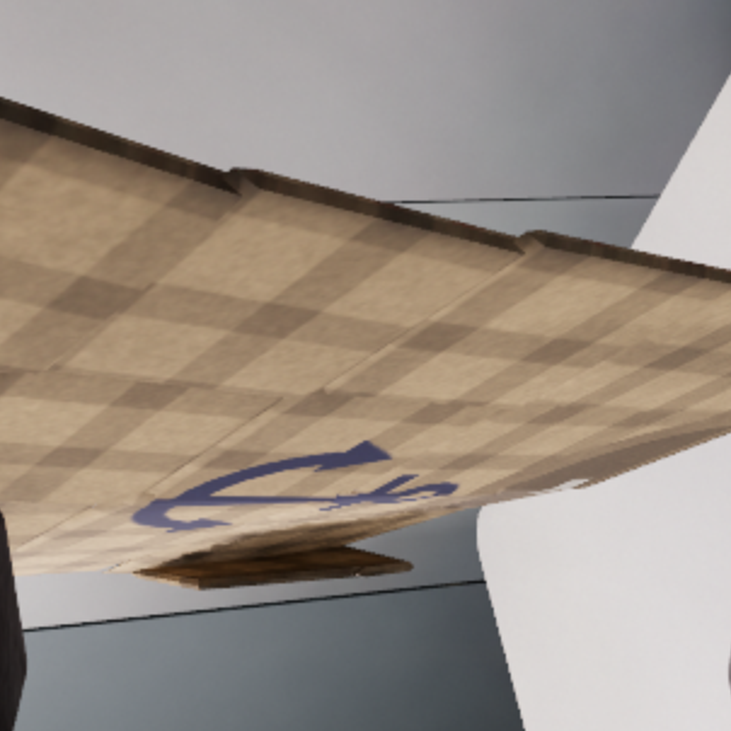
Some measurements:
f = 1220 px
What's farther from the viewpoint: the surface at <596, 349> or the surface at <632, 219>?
The surface at <632, 219>, I'd say.
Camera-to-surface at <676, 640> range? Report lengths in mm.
Estimated at 649 millimeters.
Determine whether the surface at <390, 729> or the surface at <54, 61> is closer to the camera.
The surface at <54, 61>, by the look of it.
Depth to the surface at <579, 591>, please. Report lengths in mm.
It's 763 millimeters away.
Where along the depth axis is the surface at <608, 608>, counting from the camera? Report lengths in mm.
It's roughly 725 millimeters from the lens.
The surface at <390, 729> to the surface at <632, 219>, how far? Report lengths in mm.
Roughly 548 millimeters.
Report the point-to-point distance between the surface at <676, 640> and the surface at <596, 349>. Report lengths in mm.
The distance is about 383 millimeters.
